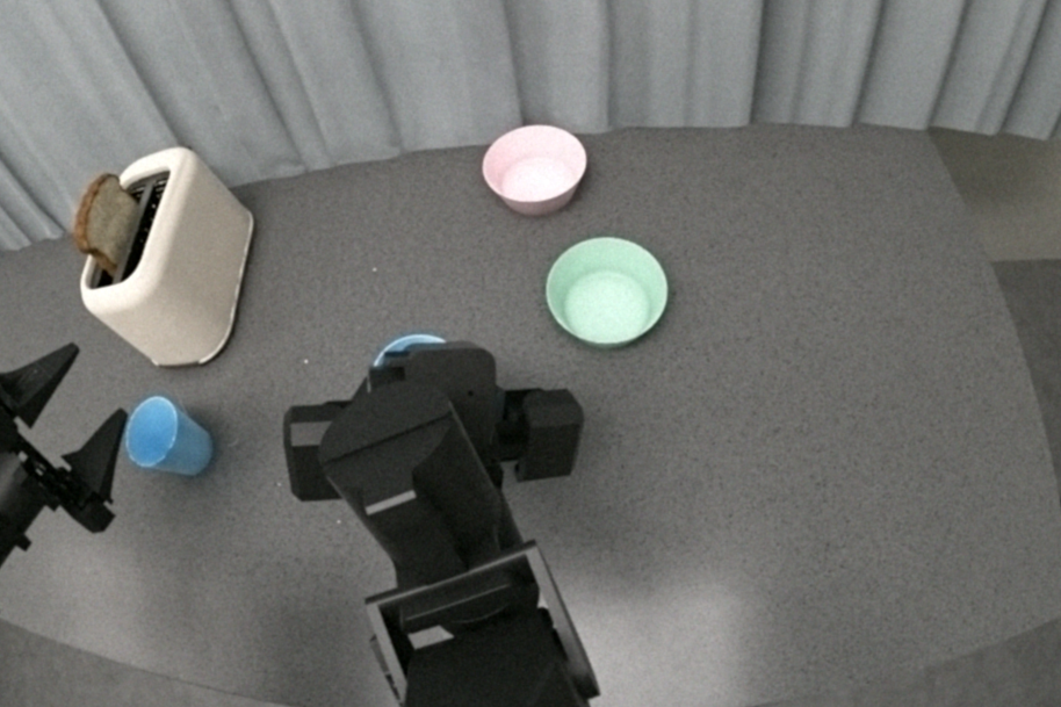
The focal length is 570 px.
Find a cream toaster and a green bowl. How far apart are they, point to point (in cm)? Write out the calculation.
Cream toaster: pixel (181, 216), depth: about 54.5 cm
Green bowl: pixel (611, 303), depth: about 57.8 cm
Difference in the image plane: about 47.3 cm
Depth difference = 57.8 - 54.5 = 3.3 cm
Distance = sqrt(difference in the image plane^2 + depth difference^2) = sqrt(47.3^2 + 3.3^2) = 47.4 cm
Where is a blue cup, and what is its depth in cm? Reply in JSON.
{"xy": [157, 420], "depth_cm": 54.4}
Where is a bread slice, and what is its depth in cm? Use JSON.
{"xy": [112, 223], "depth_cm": 51.3}
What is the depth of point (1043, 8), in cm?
43.2
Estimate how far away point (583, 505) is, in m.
0.50
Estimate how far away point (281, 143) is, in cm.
68.5
